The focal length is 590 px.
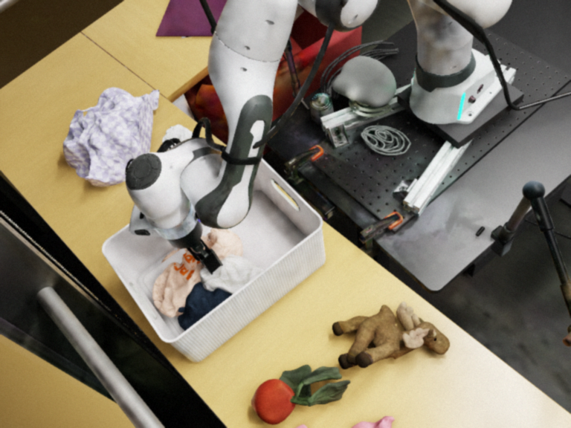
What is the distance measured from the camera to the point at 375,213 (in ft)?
4.278

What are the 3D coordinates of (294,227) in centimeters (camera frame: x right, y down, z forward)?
(2.0, 3.0, 134.8)

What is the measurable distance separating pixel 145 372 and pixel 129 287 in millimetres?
565

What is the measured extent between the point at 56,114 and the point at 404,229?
104.9 centimetres

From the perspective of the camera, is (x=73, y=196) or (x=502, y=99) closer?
(x=502, y=99)

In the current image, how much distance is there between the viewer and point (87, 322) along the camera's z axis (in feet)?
4.341

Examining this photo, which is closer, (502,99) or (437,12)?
(437,12)

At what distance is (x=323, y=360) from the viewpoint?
1.178 m

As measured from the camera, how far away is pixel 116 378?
40.84 inches

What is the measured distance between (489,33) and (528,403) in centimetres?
94.7

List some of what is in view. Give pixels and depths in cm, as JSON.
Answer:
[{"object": "red toy radish", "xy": [280, 391], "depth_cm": 109.0}, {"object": "smooth grey rounded blob", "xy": [375, 77], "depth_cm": 140.0}, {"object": "lavender white checkered cloth", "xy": [100, 145], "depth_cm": 144.3}, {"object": "peach shirt", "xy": [172, 299], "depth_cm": 123.4}, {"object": "brown plush moose", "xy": [392, 345], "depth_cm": 111.2}]

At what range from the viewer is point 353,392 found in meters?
1.135

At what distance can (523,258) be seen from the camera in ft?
6.599

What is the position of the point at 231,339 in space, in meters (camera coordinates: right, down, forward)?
(-0.114, 0.264, 1.235)

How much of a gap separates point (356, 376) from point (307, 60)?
0.890 m

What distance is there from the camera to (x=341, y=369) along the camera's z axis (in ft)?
3.813

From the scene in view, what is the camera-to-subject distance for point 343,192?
136.1 centimetres

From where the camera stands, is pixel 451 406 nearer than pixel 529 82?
Yes
